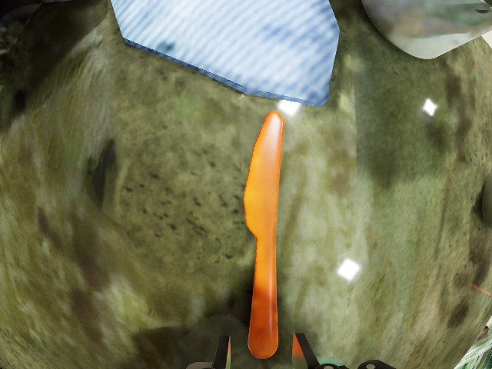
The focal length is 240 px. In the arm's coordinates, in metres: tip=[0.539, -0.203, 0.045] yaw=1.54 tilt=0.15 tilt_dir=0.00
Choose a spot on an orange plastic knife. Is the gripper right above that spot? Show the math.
Orange plastic knife: pixel (266, 301)
Spot straight below the gripper: (260, 330)
Offset right in the image ≈ 0.004 m
Offset up in the image ≈ 0.021 m
Image right, in the arm's axes = (cos(yaw), sin(yaw)) = (cos(1.54), sin(1.54)) = (0.031, 1.000)
Image up, in the arm's axes = (-sin(yaw), cos(yaw)) = (-1.000, 0.031)
Move = offset right × image right + offset up × image up = 0.004 × (0.031, 1.000) + 0.021 × (-1.000, 0.031) = (-0.021, 0.005) m
Target = tip + move = (0.539, -0.203) + (-0.021, 0.005) = (0.518, -0.198) m
Length of the move = √((-0.021)² + 0.005²) = 0.022 m
Lined up (within 0.02 m)? 0.022 ≥ 0.02, so no
